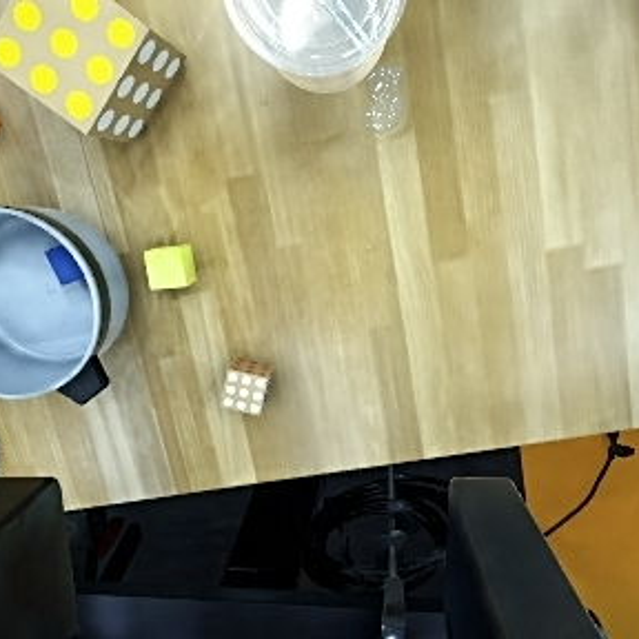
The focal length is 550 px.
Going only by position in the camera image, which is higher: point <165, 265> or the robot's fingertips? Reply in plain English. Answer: Point <165, 265> is higher in the camera image.
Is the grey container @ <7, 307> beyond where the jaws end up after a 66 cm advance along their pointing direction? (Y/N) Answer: N
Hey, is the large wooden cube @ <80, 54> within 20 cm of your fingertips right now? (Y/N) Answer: N
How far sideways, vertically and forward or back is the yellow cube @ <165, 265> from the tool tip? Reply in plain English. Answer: 11.2 cm to the left, 0.3 cm up and 31.4 cm forward to reach the yellow cube @ <165, 265>.
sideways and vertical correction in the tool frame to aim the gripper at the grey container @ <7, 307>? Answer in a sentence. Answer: The in-plane displacement from the gripper axis to the grey container @ <7, 307> amounts to 23.9 cm to the left and 3.1 cm down.
